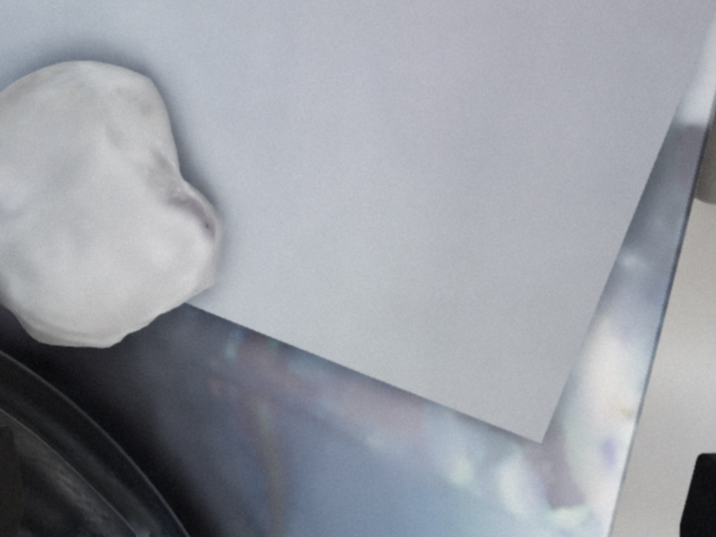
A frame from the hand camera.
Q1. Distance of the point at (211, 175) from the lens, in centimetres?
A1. 28.7 centimetres

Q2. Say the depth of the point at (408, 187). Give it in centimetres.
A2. 27.6 centimetres

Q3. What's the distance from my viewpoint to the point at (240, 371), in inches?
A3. 12.3 inches

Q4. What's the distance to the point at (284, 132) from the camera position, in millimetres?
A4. 278 millimetres

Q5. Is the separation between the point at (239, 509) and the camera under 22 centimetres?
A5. no

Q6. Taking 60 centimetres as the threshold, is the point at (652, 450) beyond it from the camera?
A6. yes

